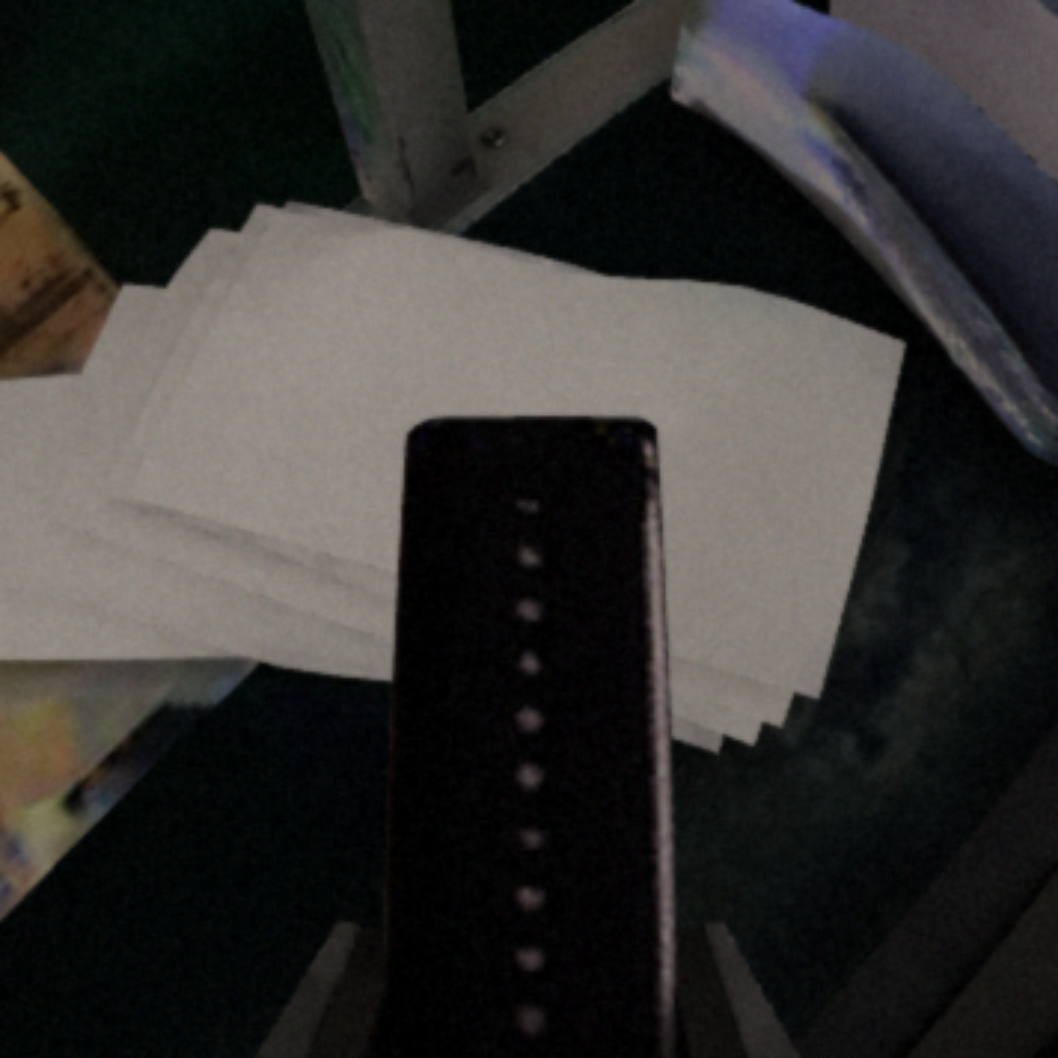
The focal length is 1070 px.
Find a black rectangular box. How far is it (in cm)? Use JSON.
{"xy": [491, 916], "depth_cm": 16.6}
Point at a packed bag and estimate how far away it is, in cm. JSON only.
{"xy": [1053, 331], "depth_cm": 30.2}
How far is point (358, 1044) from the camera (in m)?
0.146
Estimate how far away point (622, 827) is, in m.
0.171
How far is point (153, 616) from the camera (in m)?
0.357
